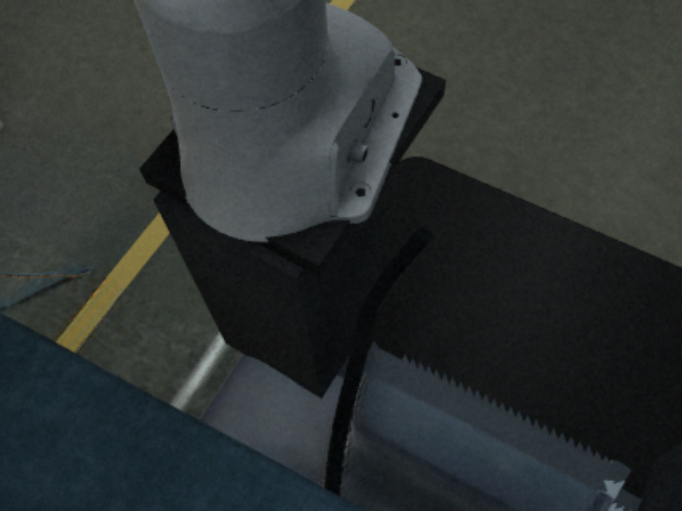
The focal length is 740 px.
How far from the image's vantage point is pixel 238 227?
56.3 cm

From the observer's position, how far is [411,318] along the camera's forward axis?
1146mm

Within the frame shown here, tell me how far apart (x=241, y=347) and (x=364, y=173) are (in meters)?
0.369

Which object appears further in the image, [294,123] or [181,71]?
[294,123]

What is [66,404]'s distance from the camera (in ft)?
1.746

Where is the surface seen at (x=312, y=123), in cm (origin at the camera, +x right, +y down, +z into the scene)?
(-1.9, -8.7, 49.3)

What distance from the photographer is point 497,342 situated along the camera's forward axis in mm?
1124

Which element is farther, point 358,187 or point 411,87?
point 411,87

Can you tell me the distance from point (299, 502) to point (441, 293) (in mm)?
701

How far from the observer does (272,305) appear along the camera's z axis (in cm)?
67.0

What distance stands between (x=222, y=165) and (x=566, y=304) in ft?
2.568

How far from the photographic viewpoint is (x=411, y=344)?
1128 millimetres

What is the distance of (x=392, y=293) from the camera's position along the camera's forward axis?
1167mm

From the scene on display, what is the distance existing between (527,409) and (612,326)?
0.625 ft

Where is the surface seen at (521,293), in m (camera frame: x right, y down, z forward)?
(0.282, 0.059, 1.159)

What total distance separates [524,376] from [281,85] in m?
0.776

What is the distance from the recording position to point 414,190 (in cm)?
124.9

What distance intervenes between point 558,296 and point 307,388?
18.96 inches

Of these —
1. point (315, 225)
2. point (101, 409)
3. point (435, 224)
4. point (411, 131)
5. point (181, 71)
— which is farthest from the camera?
point (435, 224)

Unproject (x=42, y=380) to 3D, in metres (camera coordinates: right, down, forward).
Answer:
(-0.216, 0.091, 0.541)

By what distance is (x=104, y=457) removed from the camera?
0.514m

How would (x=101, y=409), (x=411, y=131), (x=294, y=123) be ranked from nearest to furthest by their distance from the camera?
1. (x=294, y=123)
2. (x=101, y=409)
3. (x=411, y=131)

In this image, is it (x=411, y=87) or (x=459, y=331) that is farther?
(x=459, y=331)
